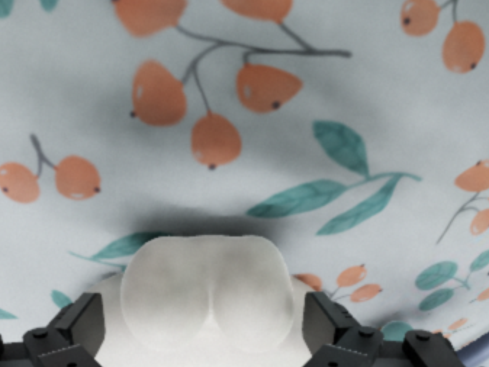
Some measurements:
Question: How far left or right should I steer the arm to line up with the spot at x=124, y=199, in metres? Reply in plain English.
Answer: To be in line with the spot at x=124, y=199, the fingertips should slide 0.035 metres left.

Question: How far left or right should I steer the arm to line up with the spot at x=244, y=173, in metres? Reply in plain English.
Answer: To be in line with the spot at x=244, y=173, the fingertips should slide 0.017 metres right.

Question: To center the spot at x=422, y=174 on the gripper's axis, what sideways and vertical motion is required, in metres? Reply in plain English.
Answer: The alignment correction needed for the spot at x=422, y=174 in gripper coordinates is 0.103 metres right and 0.060 metres up.

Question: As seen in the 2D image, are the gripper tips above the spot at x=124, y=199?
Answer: No.

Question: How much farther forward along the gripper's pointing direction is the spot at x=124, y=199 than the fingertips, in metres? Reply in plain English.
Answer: The axial distance from the jaws to the spot at x=124, y=199 is 0.014 metres.

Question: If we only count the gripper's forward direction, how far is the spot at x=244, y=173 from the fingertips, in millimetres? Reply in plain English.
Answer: Along the gripper's pointing direction, the spot at x=244, y=173 lies ahead of the fingertips by 7 millimetres.

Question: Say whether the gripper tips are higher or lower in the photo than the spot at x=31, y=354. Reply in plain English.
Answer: In the photo, the gripper tips appear higher than the spot at x=31, y=354.

